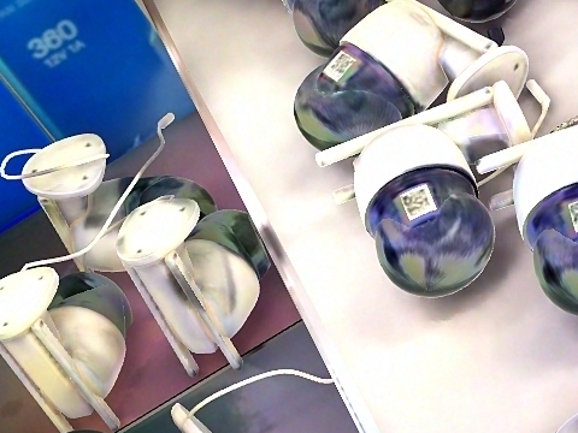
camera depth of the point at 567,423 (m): 0.93
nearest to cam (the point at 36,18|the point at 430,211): point at 430,211
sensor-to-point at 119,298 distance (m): 1.37
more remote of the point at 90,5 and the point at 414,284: point at 90,5
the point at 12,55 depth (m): 1.45
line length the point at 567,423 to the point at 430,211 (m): 0.19
